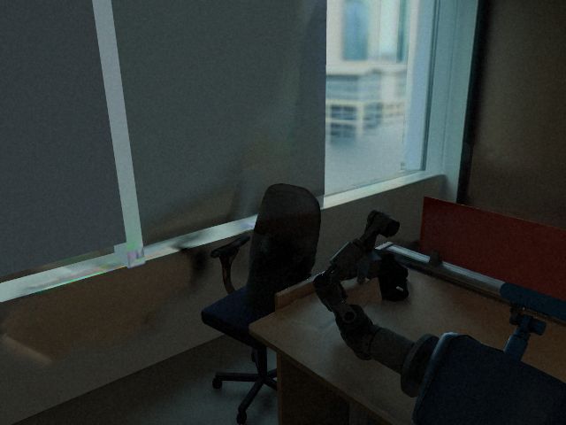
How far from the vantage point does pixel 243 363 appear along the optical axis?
2810 millimetres

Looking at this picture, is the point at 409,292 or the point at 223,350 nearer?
the point at 409,292

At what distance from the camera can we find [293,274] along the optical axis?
213.7 centimetres

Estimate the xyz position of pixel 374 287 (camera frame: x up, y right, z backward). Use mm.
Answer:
(-301, 369, -1847)

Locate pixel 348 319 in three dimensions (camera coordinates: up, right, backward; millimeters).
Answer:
(-296, 183, -1272)

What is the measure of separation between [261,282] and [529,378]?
1.508m

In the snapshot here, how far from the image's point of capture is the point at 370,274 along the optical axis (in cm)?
167.4

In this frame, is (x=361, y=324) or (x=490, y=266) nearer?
(x=361, y=324)

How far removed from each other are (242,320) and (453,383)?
135.6 cm

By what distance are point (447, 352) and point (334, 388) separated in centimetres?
56.6

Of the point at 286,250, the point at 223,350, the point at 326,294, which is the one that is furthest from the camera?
the point at 223,350

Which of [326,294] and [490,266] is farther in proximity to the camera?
[490,266]

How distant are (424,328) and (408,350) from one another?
2.380 ft

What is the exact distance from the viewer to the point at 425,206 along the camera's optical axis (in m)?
2.248

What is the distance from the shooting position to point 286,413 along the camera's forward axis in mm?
2210

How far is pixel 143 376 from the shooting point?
2.708m

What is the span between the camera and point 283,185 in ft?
8.087

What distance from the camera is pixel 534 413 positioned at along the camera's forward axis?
928 millimetres

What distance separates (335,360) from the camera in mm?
1658

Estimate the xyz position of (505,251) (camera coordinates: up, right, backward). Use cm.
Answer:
(-17.2, 97.1, -200.1)

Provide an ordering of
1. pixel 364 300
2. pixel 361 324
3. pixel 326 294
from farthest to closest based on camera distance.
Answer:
pixel 364 300
pixel 326 294
pixel 361 324

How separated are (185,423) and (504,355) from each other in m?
1.844

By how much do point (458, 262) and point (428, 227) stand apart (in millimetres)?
219
